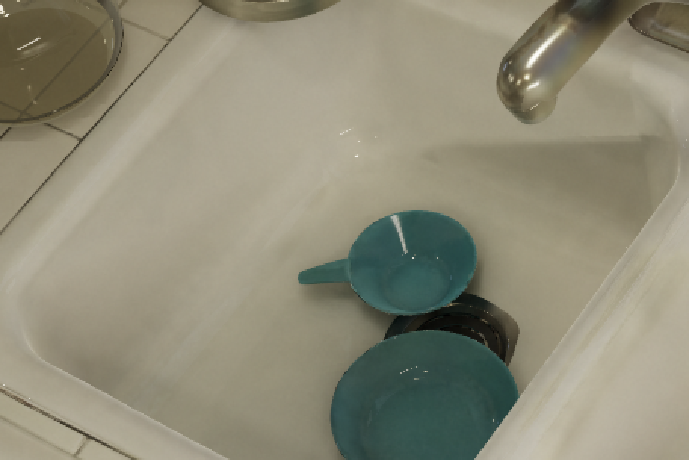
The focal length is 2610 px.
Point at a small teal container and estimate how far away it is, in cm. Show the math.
Location: (383, 264)
Endpoints: (329, 262), (477, 262)
Size in pixels = 477 - 329 = 148 px
Actual size ≈ 11.6 cm
Depth = focal length · actual size / size in pixels = 2610 · 11.6 / 148 = 204.6 cm
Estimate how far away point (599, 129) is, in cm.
197.7
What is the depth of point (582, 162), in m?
2.015
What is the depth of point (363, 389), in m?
1.988
